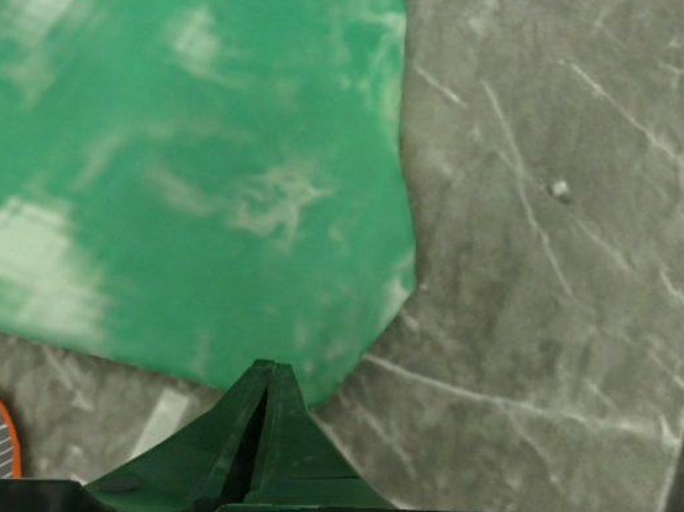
claw tip to the surface at (233, 160) distance (cm): 9.8
fingertips → the surface at (474, 53) (cm): 16.8
